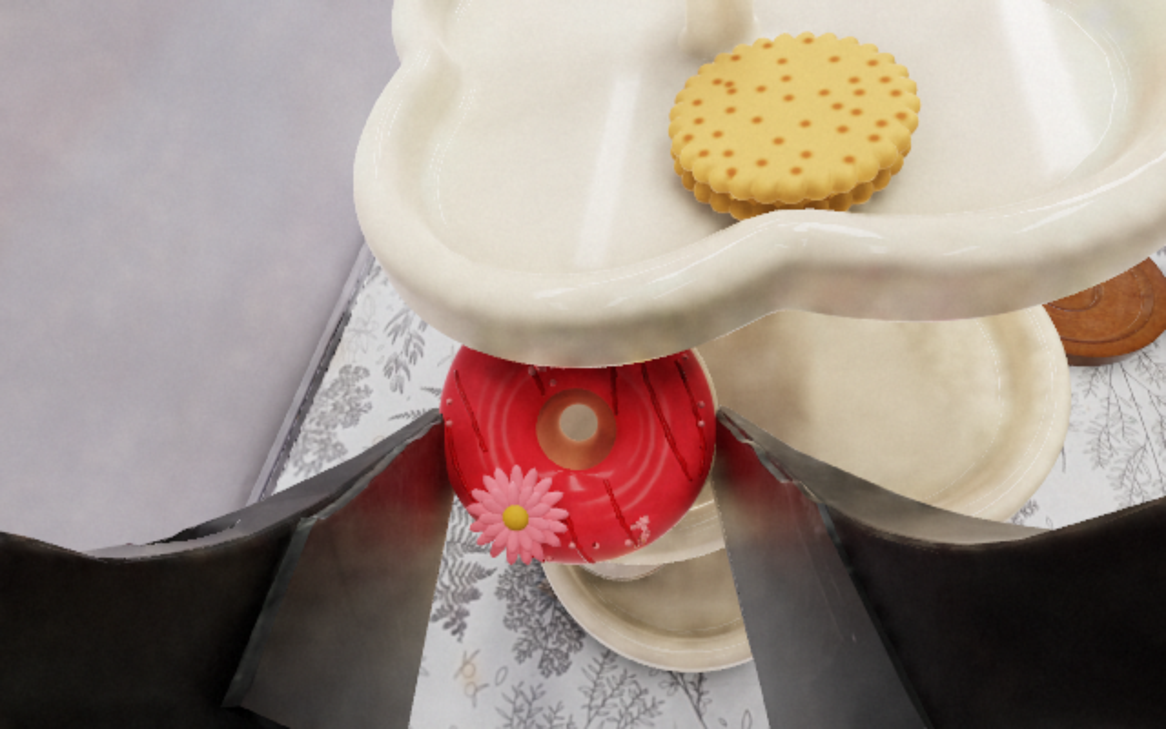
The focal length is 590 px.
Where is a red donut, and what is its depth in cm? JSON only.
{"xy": [525, 494], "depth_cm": 12.4}
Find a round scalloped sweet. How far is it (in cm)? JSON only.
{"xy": [786, 126], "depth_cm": 11.5}
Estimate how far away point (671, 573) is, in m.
0.315
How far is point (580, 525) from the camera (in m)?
0.131
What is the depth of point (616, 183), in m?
0.132
